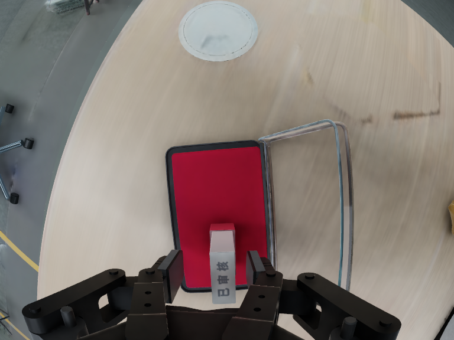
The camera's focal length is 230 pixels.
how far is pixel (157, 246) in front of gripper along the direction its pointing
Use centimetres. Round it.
5 cm.
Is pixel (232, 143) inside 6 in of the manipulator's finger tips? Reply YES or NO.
YES.
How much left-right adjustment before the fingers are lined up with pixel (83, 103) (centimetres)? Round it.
13 cm to the left.
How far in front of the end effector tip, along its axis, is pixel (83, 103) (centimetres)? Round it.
4 cm.
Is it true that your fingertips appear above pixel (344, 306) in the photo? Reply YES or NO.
YES.
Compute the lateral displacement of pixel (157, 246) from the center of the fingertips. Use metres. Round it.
0.05 m to the left.
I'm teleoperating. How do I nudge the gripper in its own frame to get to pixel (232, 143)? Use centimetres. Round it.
1 cm to the right / 9 cm up / 4 cm forward.
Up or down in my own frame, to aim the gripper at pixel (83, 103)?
Up.
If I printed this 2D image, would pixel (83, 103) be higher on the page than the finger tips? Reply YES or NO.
YES.
